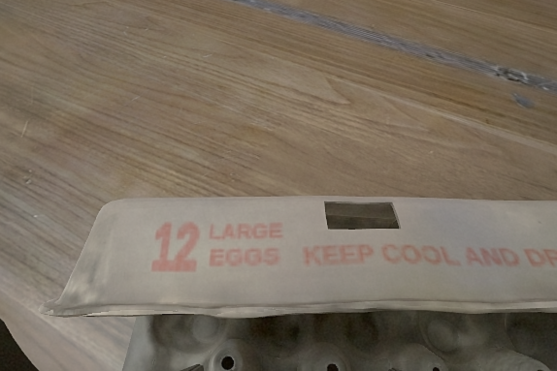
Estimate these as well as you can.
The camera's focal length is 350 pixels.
Is point (x=429, y=74) still farther away than 0.5 meters along the line the tool tip is pointing?
Options: Yes | No
No
Is point (x=421, y=337) still farther away than 0.02 meters along the line the tool tip is pointing?
Options: Yes | No
Yes
Is point (x=511, y=15) still farther away than 0.75 meters along the line the tool tip is pointing?
Options: No | Yes
No
Need the left-right offset of point (x=421, y=337) wrt the fingertips.
Options: 0.071 meters right | 0.071 meters left
0.071 meters right
what sideways move puts the gripper in line with point (x=511, y=15)?
Options: 0.243 meters right | 0.243 meters left
0.243 meters right
pointing at point (x=429, y=74): required horizontal and vertical move
Options: 0.130 meters right, then 0.096 meters up | 0.130 meters right, then 0.096 meters down | 0.130 meters left, then 0.096 meters up | 0.130 meters left, then 0.096 meters down
0.130 meters right, then 0.096 meters up
Does pointing the jaws straight at point (x=511, y=15) require an upward or a downward shift in the gripper camera image?
Options: down | up
up
